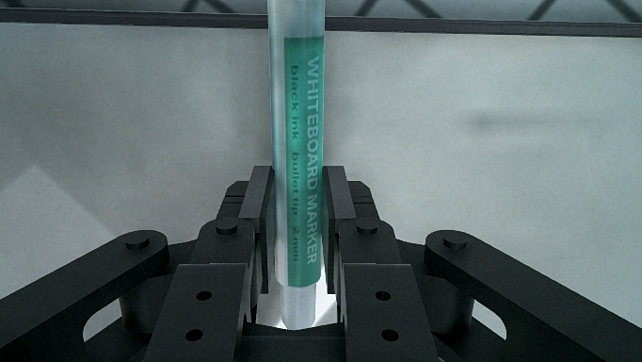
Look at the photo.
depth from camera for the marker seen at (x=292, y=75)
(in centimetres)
About 12.3 centimetres from the camera.
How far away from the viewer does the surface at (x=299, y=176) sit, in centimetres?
About 13.5 centimetres.
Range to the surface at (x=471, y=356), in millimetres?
97 millimetres, roughly.
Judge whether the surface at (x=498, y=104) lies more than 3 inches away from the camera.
yes
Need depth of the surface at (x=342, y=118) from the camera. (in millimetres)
Its depth is about 161 millimetres.
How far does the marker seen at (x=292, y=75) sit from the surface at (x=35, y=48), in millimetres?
Looks like 90 millimetres.
